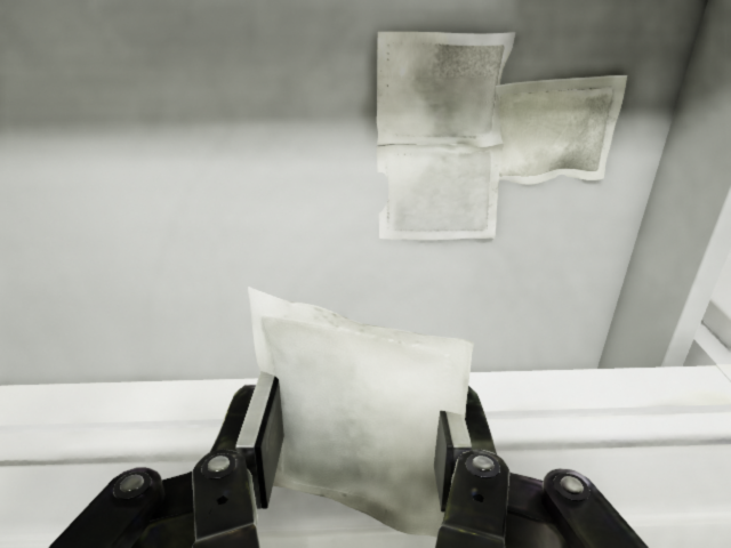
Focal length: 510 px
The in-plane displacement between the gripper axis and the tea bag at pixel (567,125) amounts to 0.122 m to the right and 0.061 m up.
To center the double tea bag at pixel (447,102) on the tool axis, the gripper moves 0.050 m to the right and 0.074 m up.
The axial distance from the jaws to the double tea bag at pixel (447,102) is 0.169 m.
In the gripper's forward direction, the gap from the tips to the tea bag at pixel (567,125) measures 0.174 m.
